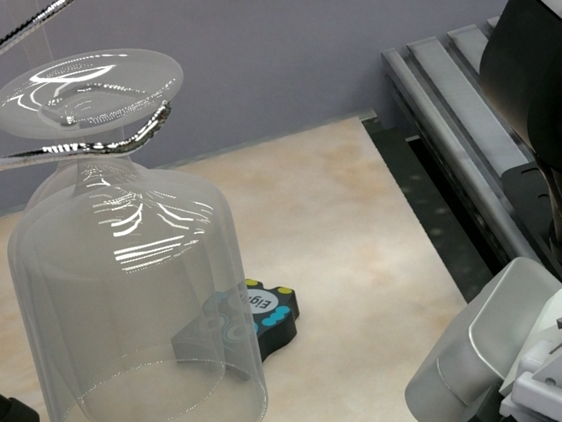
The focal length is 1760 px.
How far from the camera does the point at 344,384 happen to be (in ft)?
3.02

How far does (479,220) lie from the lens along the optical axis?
1.06 metres

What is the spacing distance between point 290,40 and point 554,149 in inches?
14.84

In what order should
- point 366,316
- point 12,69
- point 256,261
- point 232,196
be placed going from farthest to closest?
point 12,69 → point 232,196 → point 256,261 → point 366,316

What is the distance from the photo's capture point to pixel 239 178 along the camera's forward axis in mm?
1124

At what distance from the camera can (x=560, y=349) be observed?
0.33m

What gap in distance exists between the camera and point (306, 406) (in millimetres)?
912

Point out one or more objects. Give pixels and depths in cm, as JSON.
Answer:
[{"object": "silver wine glass rack", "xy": [47, 153], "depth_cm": 46.9}]

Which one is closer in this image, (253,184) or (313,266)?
(313,266)

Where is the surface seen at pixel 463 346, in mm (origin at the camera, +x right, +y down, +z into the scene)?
(37, 27, 355)

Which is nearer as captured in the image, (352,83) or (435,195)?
(435,195)

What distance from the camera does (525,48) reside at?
2.868 ft

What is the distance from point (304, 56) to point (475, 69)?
0.403 feet

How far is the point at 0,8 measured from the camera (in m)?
1.15

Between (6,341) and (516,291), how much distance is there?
678mm

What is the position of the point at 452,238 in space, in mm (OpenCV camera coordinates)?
(105, 17, 1073)

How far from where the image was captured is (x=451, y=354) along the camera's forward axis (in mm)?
358

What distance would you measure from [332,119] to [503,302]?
34.07 inches
